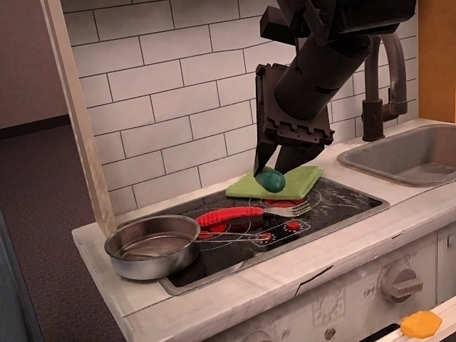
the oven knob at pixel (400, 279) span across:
4.2 centimetres
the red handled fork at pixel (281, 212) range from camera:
55.4 centimetres
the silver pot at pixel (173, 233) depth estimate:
53.8 centimetres
